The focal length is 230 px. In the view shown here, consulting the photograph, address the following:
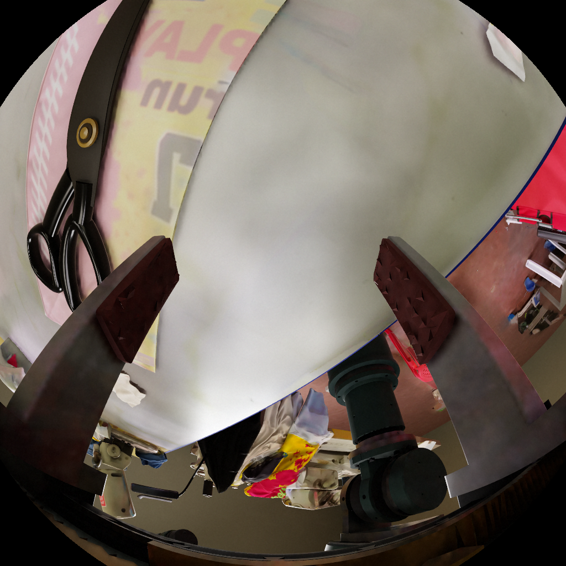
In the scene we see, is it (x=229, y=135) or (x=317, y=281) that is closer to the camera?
(x=229, y=135)

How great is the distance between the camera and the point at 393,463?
23.8cm

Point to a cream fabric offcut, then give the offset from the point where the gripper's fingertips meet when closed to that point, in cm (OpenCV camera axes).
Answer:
(124, 385), offset (-19.6, 13.7, 14.5)

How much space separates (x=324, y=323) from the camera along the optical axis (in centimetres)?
16.2

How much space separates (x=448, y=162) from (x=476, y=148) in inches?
1.13

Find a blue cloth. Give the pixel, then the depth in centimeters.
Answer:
[156,458], 38.0 centimeters

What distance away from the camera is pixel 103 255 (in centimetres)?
11.5

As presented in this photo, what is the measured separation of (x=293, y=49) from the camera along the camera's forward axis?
0.231 feet

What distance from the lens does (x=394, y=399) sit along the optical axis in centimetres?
35.3

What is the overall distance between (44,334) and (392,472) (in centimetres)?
51.5

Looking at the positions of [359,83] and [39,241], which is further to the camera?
[39,241]

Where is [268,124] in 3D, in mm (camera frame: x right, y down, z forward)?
(-7, -77, 94)

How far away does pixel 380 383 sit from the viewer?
37.7 centimetres

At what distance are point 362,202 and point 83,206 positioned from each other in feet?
0.529

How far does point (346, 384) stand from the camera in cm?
39.3

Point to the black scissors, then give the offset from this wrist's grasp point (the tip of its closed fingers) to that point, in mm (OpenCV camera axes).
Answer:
(92,145), offset (-102, -67, 3)

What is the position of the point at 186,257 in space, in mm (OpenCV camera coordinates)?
(-59, -16, 132)

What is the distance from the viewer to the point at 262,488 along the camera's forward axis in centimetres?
49.0

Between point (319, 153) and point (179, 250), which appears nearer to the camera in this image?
point (319, 153)

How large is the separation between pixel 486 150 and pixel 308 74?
122mm
